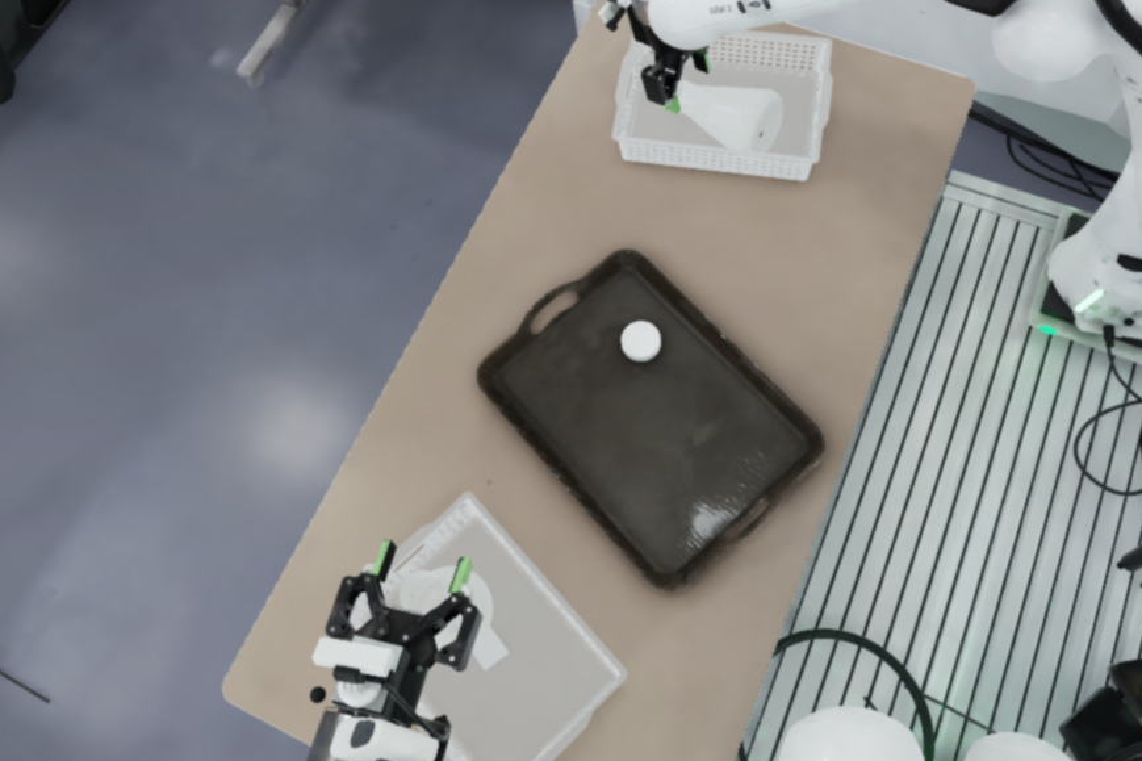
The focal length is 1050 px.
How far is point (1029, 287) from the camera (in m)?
1.567
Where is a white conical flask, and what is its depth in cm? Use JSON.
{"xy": [735, 118], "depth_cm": 145.1}
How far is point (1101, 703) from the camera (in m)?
1.299
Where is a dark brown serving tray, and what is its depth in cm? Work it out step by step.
Pixel: (693, 461)
Edges: (570, 491), (725, 336)
Apparent size = √((725 - 570)² + (491 - 336)²) = 219 px
Actual size ≈ 28.9 cm
Distance from the camera = focal length · actual size / apparent size = 1050 · 28.9 / 219 = 138.6 cm
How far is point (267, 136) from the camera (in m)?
2.703
